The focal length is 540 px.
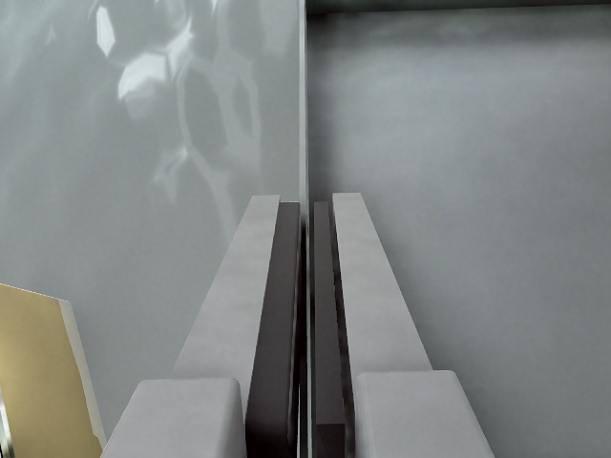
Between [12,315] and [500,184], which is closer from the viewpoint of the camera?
[500,184]

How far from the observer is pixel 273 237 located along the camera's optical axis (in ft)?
0.22

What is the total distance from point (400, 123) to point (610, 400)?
6.0cm

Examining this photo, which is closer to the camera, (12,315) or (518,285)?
(518,285)

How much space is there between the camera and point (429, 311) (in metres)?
0.09

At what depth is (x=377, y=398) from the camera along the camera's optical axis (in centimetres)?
3.4

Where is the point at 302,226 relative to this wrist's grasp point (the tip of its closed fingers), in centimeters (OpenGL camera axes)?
(-0.1, 0.2, 0.2)

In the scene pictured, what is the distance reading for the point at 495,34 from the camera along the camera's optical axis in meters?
0.12

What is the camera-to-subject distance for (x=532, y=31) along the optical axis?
12.0cm

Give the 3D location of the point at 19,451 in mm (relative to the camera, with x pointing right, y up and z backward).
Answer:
(-67, -52, -128)

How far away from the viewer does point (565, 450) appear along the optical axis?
0.07 m

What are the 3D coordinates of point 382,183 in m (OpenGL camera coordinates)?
(0.014, 0.008, -0.099)

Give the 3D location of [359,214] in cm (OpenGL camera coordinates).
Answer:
(0.7, 0.2, -7.2)

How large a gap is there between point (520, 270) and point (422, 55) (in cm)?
5.5

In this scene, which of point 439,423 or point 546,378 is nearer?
point 439,423

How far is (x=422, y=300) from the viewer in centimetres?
8.6

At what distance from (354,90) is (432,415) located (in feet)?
0.30

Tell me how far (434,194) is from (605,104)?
0.04 metres

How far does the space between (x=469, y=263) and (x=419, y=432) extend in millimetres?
62

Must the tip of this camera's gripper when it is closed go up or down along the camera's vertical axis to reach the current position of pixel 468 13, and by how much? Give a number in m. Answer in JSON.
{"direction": "up", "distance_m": 0.052}

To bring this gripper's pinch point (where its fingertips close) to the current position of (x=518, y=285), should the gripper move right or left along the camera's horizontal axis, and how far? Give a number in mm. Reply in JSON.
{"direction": "right", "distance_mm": 34}

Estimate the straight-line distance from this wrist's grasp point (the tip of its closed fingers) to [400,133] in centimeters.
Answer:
3.6

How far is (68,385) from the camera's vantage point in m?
0.16

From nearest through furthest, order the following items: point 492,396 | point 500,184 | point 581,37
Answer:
point 492,396, point 500,184, point 581,37

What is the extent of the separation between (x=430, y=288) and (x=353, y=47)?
61 mm

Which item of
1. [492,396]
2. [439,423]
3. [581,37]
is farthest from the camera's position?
[581,37]

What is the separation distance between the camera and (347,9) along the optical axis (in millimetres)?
126
